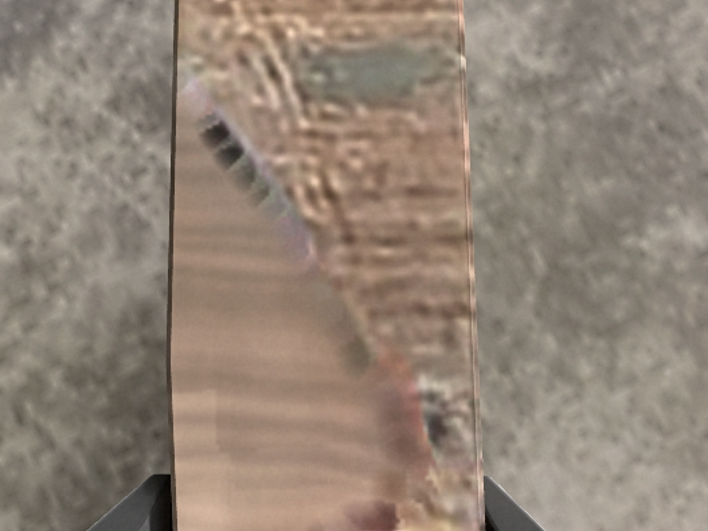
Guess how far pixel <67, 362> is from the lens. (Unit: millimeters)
225 millimeters
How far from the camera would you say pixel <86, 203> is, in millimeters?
230 millimeters
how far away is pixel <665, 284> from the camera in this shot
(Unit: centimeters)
23.0 centimeters
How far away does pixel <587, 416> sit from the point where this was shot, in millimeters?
226 millimeters
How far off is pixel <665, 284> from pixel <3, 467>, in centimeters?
19.1 centimeters
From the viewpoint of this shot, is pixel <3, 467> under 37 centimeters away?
yes
